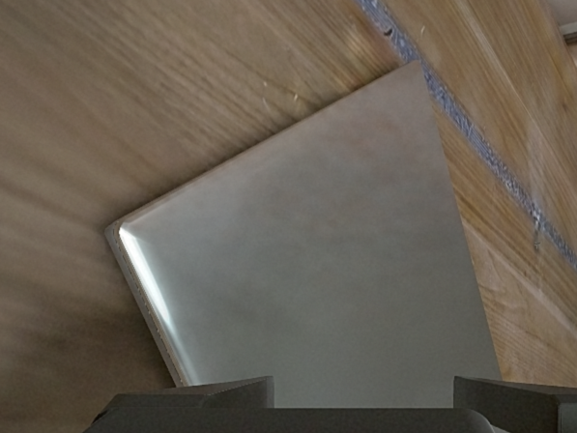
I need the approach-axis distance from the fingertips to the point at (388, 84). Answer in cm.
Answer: 15.8 centimetres along the approach axis.
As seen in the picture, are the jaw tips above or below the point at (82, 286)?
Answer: In the picture, the jaw tips are below the point at (82, 286).
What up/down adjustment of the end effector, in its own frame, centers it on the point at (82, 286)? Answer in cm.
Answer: You'd move 3.0 centimetres up.
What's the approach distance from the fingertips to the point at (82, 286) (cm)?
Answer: 2.0 centimetres more.
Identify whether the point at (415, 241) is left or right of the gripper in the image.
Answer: Right, judging by the image.
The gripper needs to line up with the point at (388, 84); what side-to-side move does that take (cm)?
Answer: Looks like 2.0 centimetres to the right.
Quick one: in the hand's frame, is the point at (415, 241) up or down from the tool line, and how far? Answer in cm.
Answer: Shift 2.0 centimetres up.
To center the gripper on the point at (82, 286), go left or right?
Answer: The point at (82, 286)? left.
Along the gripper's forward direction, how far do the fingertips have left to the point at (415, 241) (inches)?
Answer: Around 6.4 inches to go.
